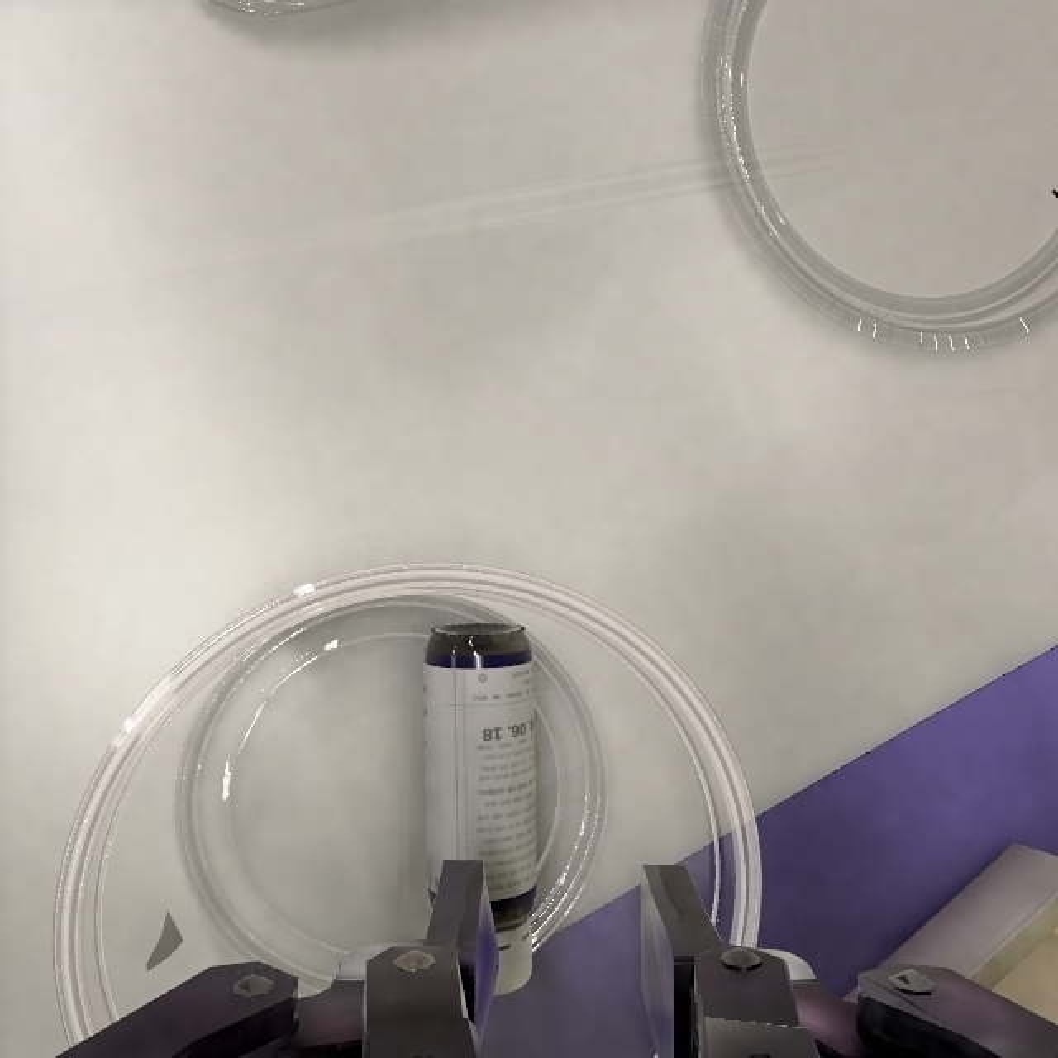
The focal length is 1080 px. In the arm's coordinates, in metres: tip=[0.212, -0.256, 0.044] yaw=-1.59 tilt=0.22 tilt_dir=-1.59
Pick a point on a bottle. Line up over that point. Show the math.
Bottle: pixel (462, 667)
Spot straight below the gripper: (507, 824)
Gap right in the picture: about -0.010 m
Gap up in the picture: about 0.034 m
Picture right, in the arm's axes = (cos(yaw), sin(yaw)) = (cos(-1.59), sin(-1.59)) = (-0.019, -1.000)
Picture up, in the arm's axes = (-sin(yaw), cos(yaw)) = (1.000, -0.019)
Move = gap right * picture right + gap up * picture up = -0.010 * (-0.019, -1.000) + 0.034 * (1.000, -0.019) = (0.034, 0.009) m
Goal = tip + move = (0.212, -0.256) + (0.034, 0.009) = (0.246, -0.247) m
Distance to move = sqrt(0.034^2 + 0.009^2) = 0.035 m
Lined up before the move (within 0.02 m)? 0.035 >= 0.02, so no
